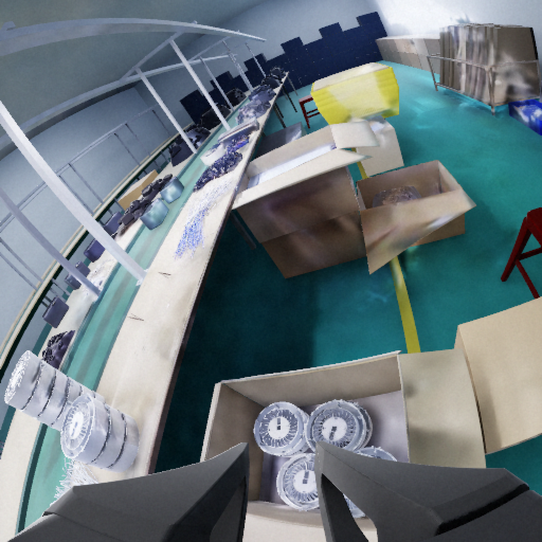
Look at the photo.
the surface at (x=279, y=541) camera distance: 33 centimeters
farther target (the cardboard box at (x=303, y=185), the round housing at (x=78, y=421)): the cardboard box
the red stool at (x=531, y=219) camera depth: 62 centimeters
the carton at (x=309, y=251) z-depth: 148 centimeters
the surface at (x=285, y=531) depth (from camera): 34 centimeters
